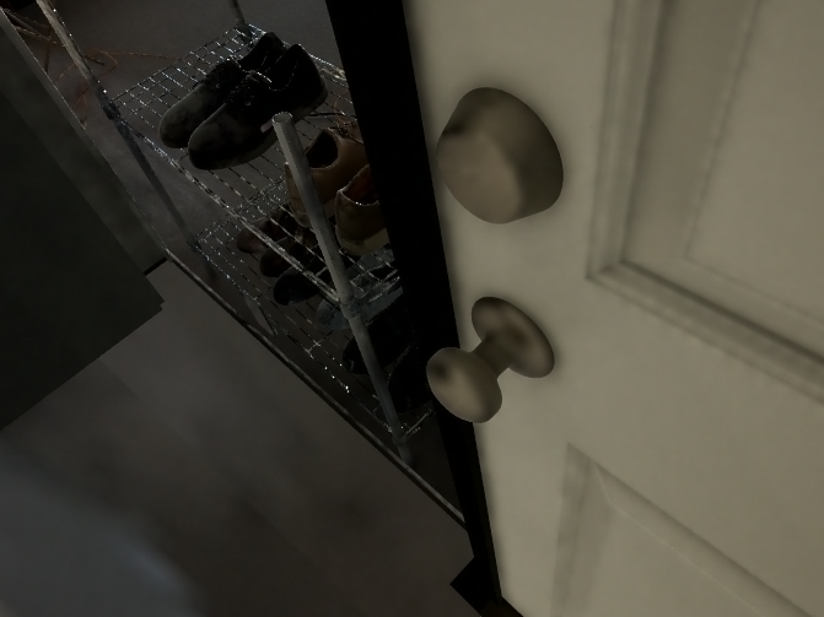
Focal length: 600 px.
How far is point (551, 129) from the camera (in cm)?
24.1
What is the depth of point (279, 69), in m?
1.178
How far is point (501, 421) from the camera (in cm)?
50.4
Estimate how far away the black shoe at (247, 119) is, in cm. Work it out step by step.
Actual span ≈ 30.9 cm
Opposite edges: (193, 165), (315, 63)
Apparent span = √((315 - 193)² + (165 - 63)²) = 159 px
Depth = focal length · actual span / apparent span = 600 · 30.9 / 159 = 116.6 cm
